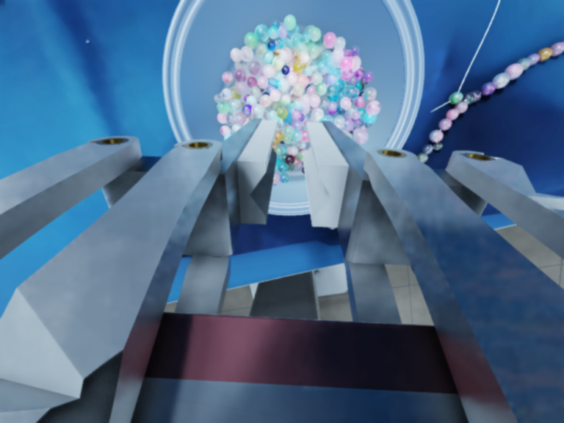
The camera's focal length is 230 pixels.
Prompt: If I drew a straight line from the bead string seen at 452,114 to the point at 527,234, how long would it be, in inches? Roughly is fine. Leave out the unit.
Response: 46

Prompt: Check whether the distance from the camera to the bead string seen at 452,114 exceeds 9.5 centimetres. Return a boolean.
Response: true

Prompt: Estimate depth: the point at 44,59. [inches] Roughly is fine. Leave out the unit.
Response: 8

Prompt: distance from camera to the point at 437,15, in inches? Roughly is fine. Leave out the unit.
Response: 7

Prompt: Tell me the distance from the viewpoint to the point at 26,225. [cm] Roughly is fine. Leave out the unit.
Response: 3

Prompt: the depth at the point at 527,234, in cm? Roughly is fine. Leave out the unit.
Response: 94

